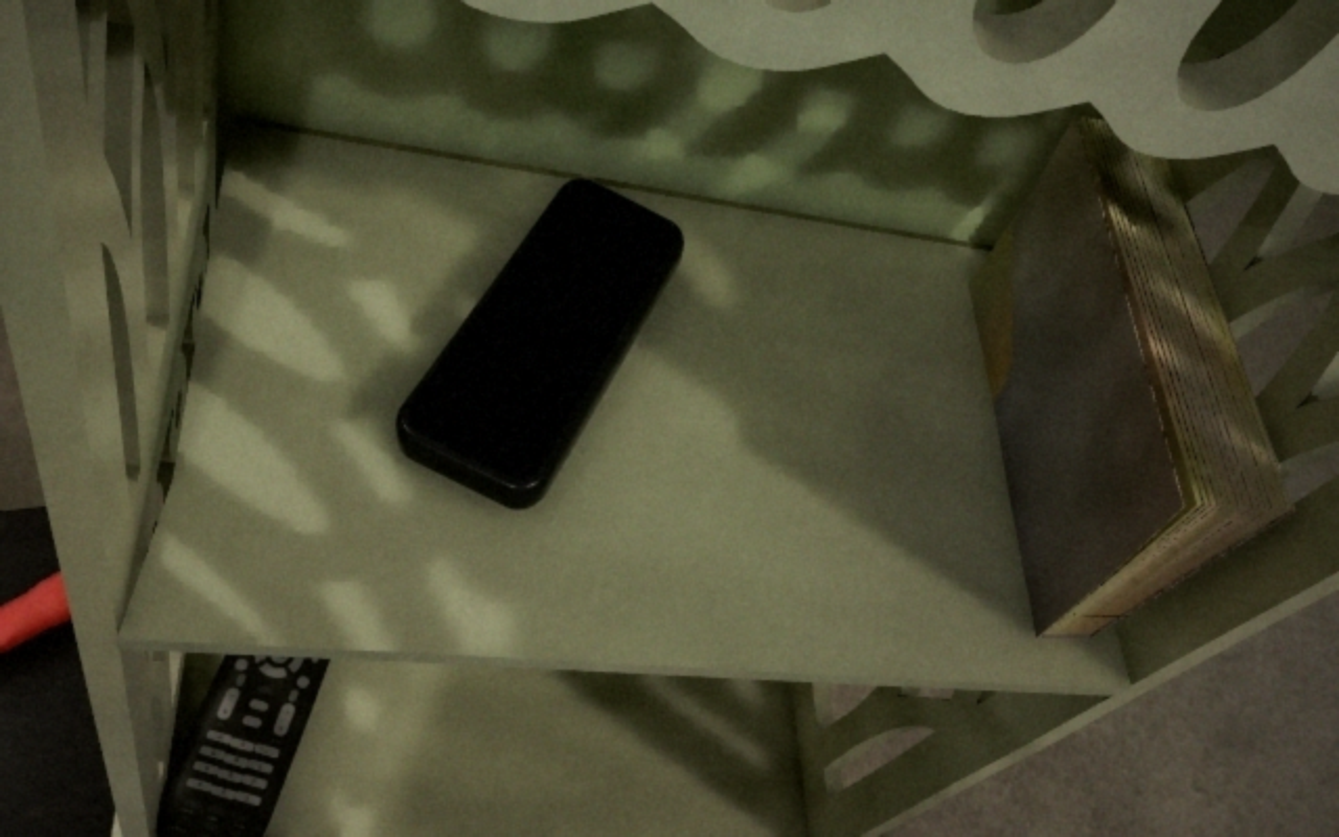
How wide is the black rounded slab at (x=490, y=371), for grasping purposes in inches? Just the number.
2.3
How far away from the viewer does the black rounded slab at (x=490, y=371) sit in inches? Just the number.
17.1
please estimate depth for the book at (x=1132, y=496)
Give it in inches. Just the number.
16.3
